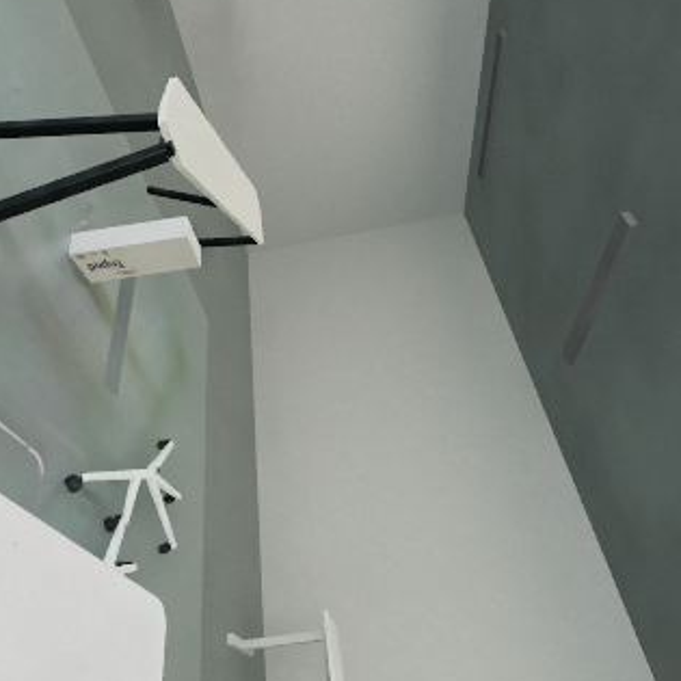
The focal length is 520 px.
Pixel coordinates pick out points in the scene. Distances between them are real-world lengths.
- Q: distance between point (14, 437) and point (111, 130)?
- about 100cm
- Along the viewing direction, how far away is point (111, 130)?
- about 158cm
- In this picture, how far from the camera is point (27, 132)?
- about 161cm
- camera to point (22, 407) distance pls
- about 163cm
